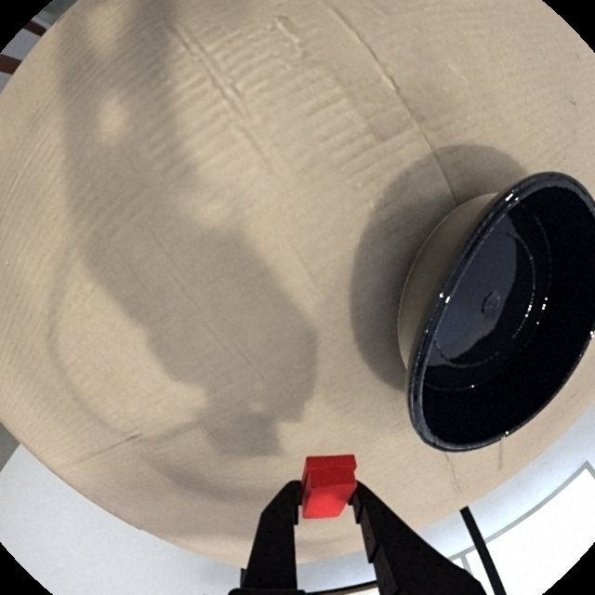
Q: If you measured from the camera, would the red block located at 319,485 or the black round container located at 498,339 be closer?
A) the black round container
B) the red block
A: B
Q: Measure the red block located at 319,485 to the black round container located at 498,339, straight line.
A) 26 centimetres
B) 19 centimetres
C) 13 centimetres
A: C
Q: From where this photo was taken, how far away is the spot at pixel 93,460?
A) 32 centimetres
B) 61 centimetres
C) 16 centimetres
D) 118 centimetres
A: C
